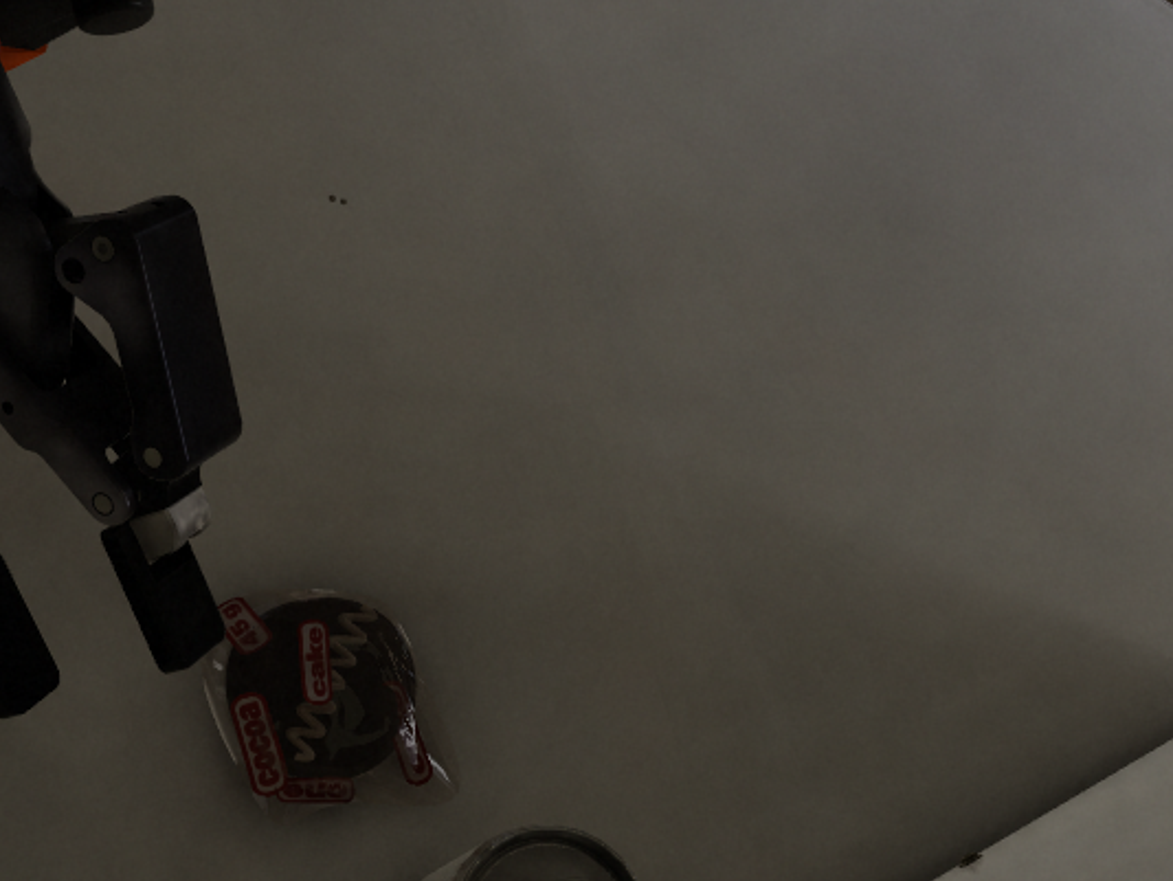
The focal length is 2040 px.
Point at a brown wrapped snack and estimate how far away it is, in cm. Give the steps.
Pixel: (348, 671)
Endpoints: (276, 589), (361, 801)
Span in pixels = sqrt((361 - 276)^2 + (801 - 589)^2) = 228 px
Actual span ≈ 7.7 cm
Depth = focal length * actual span / span in pixels = 2040 * 7.7 / 228 = 68.9 cm
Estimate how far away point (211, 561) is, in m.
0.728
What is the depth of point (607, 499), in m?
0.751
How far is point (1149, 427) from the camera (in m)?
0.783
